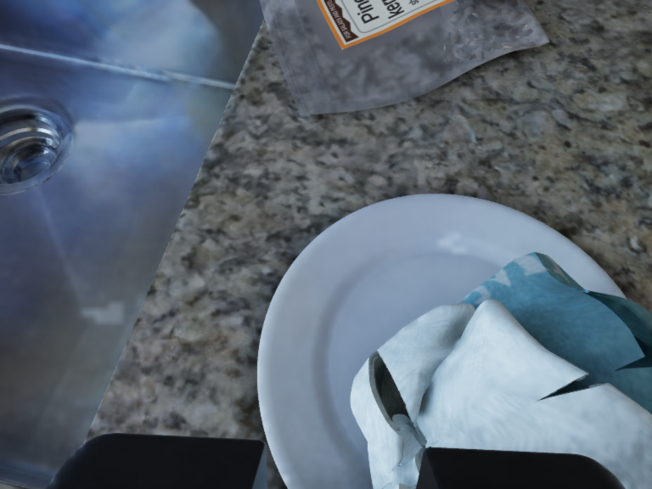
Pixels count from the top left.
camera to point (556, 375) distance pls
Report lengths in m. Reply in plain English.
From the viewpoint of this photo, point (556, 375) is 0.119 m away.
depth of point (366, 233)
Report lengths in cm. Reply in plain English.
Looking through the camera, point (366, 233) is about 25.8 cm away.
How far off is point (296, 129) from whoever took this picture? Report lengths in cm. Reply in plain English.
Measured from the camera, point (296, 129) is 30.3 cm away.
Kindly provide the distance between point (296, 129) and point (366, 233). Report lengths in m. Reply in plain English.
Measured in 3D, the distance from point (296, 129) to point (366, 233) is 0.089 m.
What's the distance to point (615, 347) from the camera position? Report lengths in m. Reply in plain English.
Point (615, 347) lies at roughly 0.143 m from the camera.
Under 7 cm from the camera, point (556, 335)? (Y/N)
N
